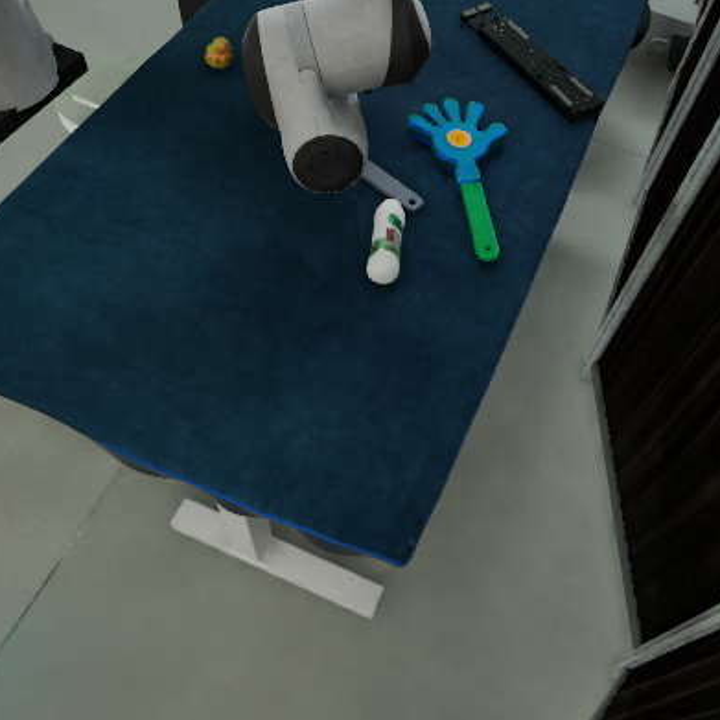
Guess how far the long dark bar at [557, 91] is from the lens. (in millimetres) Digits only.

984

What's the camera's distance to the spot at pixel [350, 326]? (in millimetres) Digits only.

811

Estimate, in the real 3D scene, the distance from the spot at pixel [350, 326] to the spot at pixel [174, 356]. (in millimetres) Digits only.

185

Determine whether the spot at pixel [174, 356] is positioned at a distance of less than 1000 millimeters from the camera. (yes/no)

yes

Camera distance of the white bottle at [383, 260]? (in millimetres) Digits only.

808

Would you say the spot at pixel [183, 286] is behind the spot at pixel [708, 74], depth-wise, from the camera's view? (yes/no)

no

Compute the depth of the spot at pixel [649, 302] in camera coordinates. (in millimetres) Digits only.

1268

